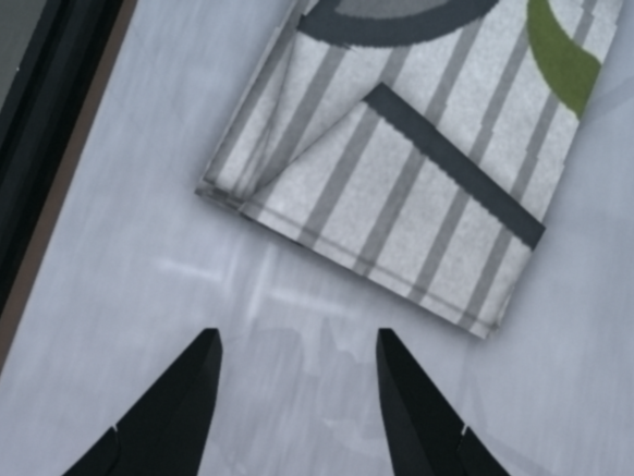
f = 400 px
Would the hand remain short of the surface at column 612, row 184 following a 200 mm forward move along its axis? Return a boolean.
False
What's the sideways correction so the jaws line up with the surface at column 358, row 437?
Right 23 mm.
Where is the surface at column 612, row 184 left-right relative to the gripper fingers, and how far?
Right 156 mm.
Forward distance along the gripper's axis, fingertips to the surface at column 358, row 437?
Approximately 20 mm.
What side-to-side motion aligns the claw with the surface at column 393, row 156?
Right 38 mm.
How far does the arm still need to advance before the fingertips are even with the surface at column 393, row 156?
Approximately 90 mm.
